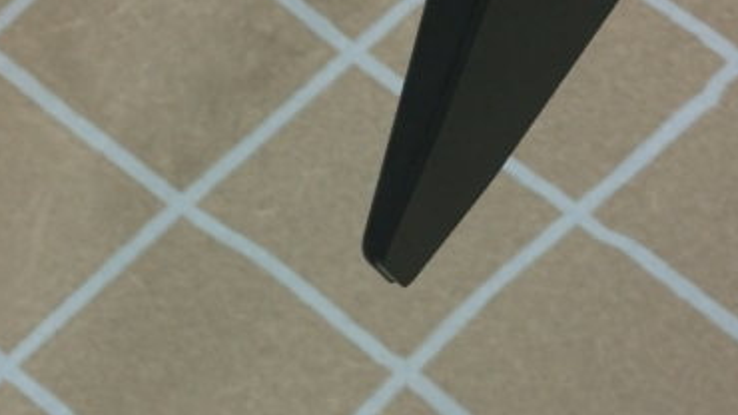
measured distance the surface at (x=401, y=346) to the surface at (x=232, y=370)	1.0 inches
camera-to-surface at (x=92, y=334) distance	27.6 inches
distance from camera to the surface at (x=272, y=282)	27.8 inches
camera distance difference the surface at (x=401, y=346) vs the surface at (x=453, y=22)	10.8 inches
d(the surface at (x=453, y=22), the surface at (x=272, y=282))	11.2 inches
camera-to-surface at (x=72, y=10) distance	29.0 inches
